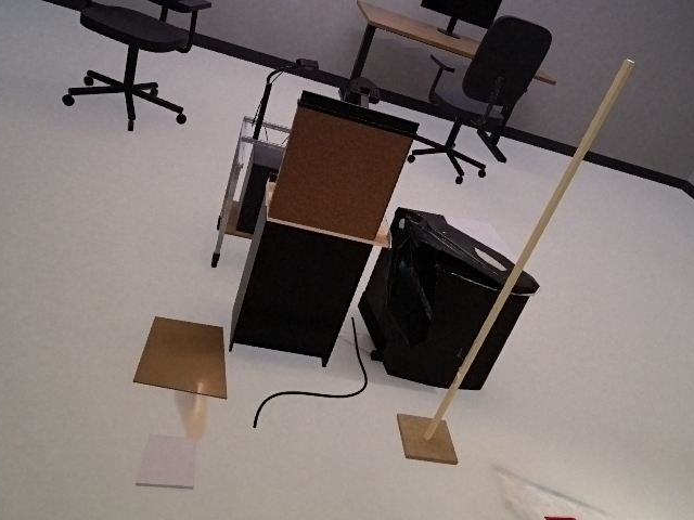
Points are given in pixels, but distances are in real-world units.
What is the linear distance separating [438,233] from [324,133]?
0.592m

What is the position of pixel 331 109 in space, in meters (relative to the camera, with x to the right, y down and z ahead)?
(-0.043, -0.412, 1.716)

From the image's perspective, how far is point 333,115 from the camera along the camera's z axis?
172.2 cm

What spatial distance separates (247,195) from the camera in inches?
94.37

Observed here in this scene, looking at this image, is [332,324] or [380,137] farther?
[332,324]

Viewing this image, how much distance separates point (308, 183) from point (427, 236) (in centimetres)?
47.2

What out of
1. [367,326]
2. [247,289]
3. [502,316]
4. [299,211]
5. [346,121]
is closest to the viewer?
[346,121]

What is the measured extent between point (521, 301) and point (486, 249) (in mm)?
221

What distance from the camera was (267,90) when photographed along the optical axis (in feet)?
7.364

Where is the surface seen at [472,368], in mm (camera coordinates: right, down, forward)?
(465, 405, 2306)

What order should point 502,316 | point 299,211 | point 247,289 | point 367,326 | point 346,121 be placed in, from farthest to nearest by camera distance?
point 367,326 → point 502,316 → point 247,289 → point 299,211 → point 346,121

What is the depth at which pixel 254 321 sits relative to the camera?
2077 millimetres

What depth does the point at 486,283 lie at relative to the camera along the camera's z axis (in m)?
2.038

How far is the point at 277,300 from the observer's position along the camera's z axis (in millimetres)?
2041

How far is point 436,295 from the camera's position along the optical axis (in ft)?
6.973

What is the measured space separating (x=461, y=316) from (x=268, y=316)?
0.665 metres

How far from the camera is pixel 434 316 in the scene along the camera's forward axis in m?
2.167

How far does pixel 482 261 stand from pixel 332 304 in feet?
1.724

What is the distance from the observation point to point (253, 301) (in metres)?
2.034

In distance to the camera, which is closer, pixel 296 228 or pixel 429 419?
pixel 296 228

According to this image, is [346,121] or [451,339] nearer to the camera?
[346,121]

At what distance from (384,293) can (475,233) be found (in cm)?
41.8

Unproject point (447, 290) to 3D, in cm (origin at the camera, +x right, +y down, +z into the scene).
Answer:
(34.2, 10.5, 211.6)
